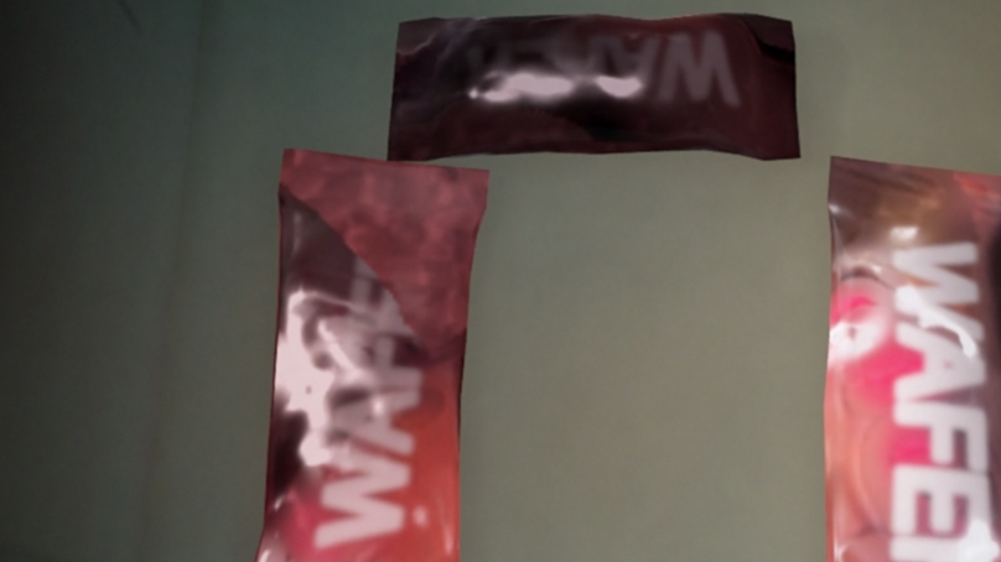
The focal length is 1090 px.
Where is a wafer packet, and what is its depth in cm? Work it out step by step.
Pixel: (472, 114)
Endpoints: (392, 87), (796, 86)
Size in the image = √((796 - 392)² + (87 - 86)²) = 404 px
True size ≈ 7.7 cm
Depth = focal length · true size / size in the image = 1090 · 7.7 / 404 = 20.8 cm
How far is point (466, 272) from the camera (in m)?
0.196
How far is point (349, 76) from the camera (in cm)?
21.5
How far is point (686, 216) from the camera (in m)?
0.207
